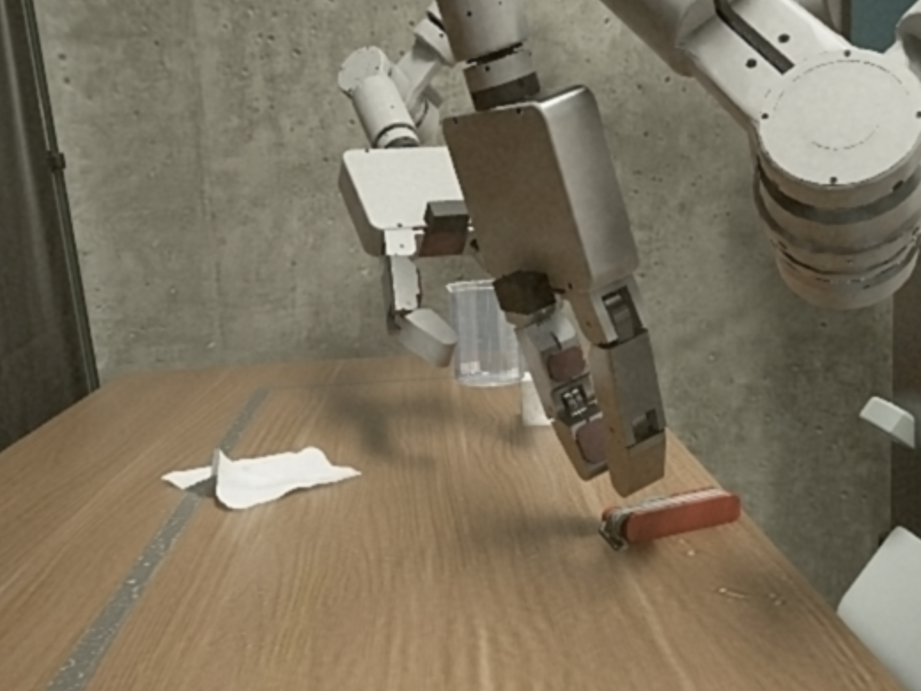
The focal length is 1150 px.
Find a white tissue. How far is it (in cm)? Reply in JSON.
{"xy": [231, 475], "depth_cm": 103.4}
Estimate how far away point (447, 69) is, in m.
1.728
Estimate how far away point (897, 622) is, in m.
1.102
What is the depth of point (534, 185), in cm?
75.0
